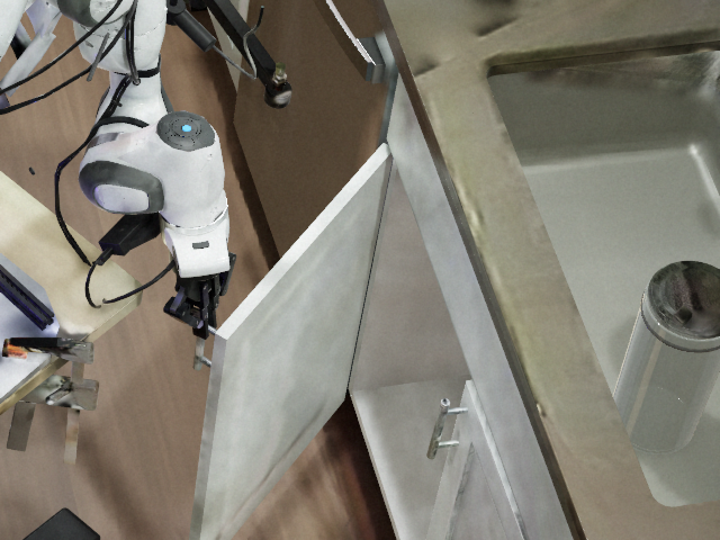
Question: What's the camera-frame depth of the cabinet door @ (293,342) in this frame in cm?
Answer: ~367 cm

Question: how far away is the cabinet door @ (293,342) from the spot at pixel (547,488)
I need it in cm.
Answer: ~64 cm

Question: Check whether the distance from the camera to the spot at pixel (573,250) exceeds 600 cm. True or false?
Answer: False

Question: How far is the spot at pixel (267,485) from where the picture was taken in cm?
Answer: ~393 cm

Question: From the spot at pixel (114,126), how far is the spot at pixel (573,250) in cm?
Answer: ~70 cm

